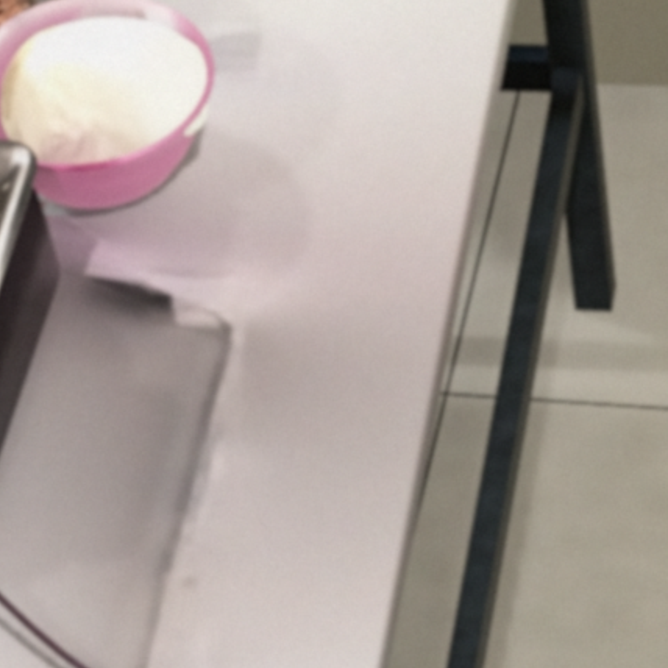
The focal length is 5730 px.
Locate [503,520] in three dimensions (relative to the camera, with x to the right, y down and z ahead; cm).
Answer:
(14.1, 15.5, 477.7)

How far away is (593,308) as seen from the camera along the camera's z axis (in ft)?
17.583

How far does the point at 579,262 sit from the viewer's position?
5.319m

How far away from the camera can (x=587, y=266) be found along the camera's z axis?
5.320 m

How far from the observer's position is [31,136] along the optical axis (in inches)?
161.59

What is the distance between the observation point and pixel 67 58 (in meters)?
4.123

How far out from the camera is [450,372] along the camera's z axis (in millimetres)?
5328

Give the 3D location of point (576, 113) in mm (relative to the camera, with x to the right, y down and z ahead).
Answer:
(217, -197, 5120)

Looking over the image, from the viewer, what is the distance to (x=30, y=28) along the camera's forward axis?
417.9 cm

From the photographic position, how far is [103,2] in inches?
164.55

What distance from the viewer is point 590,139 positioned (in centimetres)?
520.1
